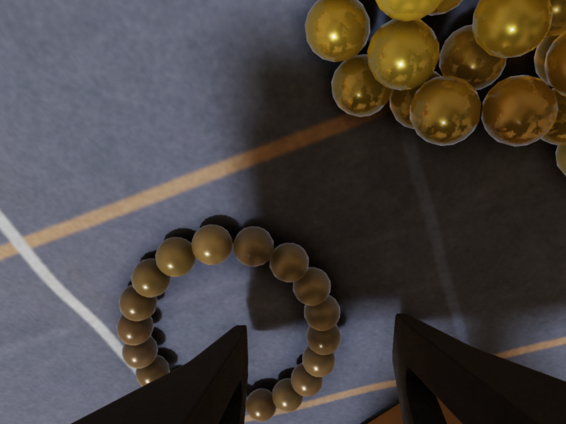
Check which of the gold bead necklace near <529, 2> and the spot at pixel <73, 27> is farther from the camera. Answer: the spot at pixel <73, 27>
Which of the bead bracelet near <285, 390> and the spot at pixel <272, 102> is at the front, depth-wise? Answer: the spot at pixel <272, 102>
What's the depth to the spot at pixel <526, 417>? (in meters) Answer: 0.060 metres
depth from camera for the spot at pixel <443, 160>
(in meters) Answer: 0.106 metres
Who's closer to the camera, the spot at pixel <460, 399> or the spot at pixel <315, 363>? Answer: the spot at pixel <460, 399>
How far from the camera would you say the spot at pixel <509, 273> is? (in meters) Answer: 0.126 metres
